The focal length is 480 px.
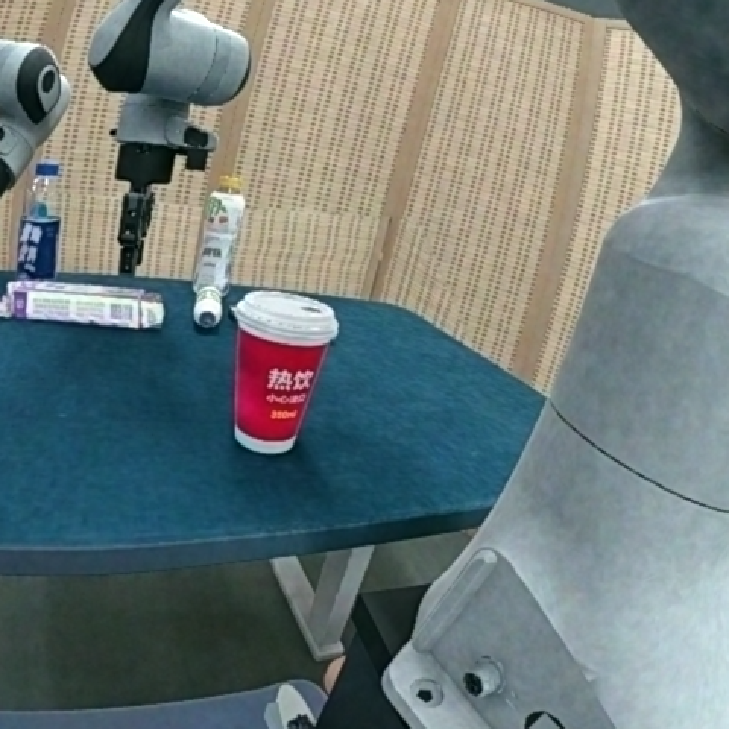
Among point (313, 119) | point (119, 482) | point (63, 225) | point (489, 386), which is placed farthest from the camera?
point (313, 119)

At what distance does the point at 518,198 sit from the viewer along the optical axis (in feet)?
4.115

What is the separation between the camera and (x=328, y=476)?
14.74 inches

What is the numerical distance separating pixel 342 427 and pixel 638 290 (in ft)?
1.149

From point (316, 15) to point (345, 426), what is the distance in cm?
117.5

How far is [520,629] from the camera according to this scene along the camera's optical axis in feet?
0.517

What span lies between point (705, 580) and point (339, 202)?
128.7cm

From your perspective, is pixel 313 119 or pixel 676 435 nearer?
pixel 676 435

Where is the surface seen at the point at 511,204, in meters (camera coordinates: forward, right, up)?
(1.264, 0.416, 0.460)

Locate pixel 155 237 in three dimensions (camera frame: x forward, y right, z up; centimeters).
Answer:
(114.3, -54.4, 34.3)

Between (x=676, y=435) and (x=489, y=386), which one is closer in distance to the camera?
(x=676, y=435)

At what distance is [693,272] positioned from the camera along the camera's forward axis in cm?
12.5

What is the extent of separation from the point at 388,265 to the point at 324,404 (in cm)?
95.5

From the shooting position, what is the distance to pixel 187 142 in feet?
1.645

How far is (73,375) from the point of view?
16.31 inches

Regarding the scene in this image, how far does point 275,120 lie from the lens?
45.11 inches

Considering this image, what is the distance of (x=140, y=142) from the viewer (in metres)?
0.474

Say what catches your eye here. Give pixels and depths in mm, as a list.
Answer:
- red cup (287,371): 351 mm
- white bottle (231,208): 744 mm
- clear bottle (35,211): 570 mm
